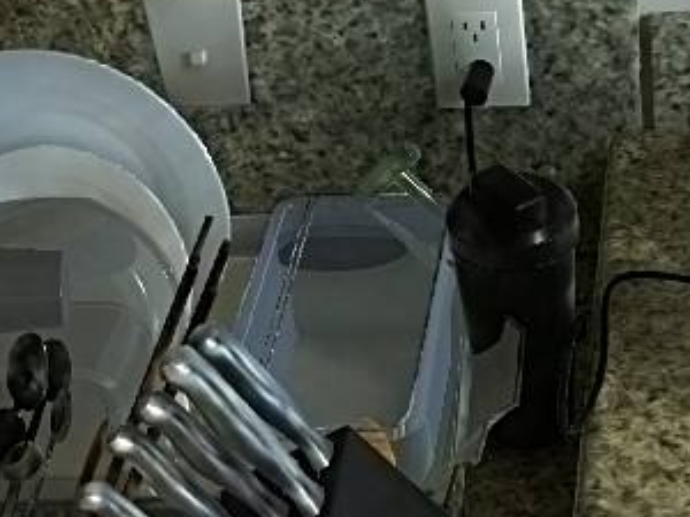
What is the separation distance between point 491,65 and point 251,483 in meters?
0.547

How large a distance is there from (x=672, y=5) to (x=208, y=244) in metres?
0.411

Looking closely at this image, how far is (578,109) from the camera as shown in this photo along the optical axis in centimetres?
159.6

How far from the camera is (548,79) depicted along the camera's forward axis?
1.584 meters

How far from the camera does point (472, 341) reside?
142.9cm

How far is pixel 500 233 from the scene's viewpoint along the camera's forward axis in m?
1.351

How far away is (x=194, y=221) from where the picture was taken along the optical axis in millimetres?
1486

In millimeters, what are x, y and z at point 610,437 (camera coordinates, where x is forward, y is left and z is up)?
(1302, -176, -119)

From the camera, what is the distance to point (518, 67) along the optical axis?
1.578 meters

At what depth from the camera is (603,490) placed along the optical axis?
1.260 m

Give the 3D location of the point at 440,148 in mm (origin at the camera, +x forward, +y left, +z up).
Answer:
(1638, -79, 91)

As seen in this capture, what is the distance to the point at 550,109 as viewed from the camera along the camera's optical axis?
160.0 cm

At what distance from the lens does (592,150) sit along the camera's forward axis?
161.6cm

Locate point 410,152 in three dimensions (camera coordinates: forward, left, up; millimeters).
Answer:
(1488, -49, 79)
